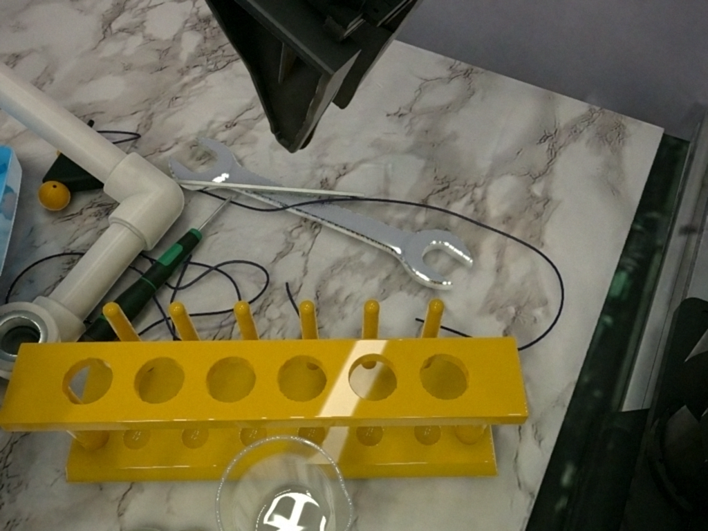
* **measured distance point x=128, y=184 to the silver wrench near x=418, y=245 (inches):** 8
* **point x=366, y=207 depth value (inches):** 18
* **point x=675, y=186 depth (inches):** 19
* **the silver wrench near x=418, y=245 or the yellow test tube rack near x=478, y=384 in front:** yellow test tube rack
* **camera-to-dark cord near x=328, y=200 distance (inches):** 17
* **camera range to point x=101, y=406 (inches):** 11
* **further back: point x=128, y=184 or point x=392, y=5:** point x=128, y=184
